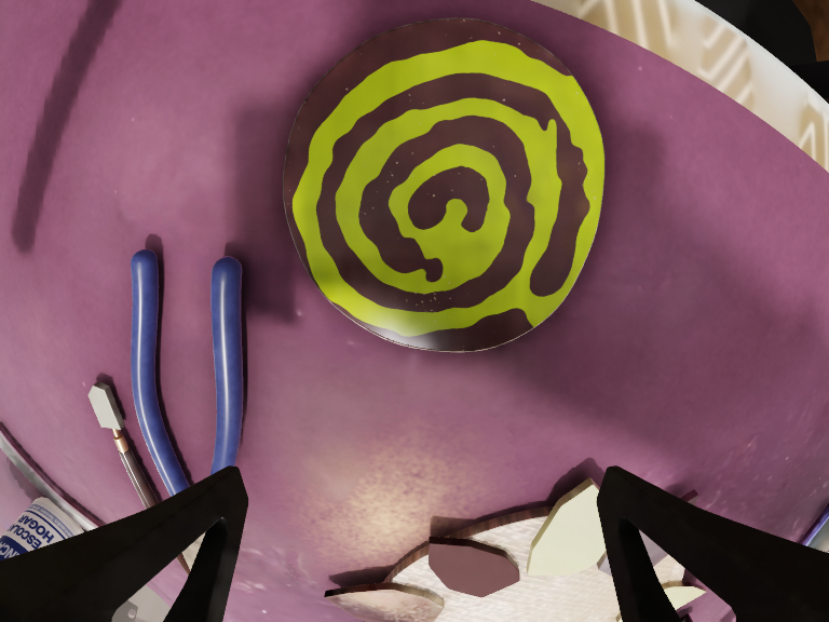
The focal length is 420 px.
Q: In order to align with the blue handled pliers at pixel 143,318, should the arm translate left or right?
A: left
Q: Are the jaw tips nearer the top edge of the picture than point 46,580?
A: yes
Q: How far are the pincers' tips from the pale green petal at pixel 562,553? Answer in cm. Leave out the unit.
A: 12.7
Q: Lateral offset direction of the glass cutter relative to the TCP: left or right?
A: left
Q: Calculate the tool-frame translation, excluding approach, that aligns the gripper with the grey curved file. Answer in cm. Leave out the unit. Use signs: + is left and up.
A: [+25.7, -10.1]
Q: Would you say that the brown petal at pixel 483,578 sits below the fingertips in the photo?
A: yes
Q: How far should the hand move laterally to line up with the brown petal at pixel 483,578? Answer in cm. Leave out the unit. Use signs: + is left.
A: -3.2
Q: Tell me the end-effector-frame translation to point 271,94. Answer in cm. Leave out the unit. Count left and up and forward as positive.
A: [+5.3, +10.7, +6.6]
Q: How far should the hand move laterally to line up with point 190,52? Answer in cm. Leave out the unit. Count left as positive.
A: +8.7
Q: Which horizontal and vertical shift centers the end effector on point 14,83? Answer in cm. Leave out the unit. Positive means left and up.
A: [+20.1, +14.5]
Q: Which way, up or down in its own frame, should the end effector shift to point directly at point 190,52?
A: up
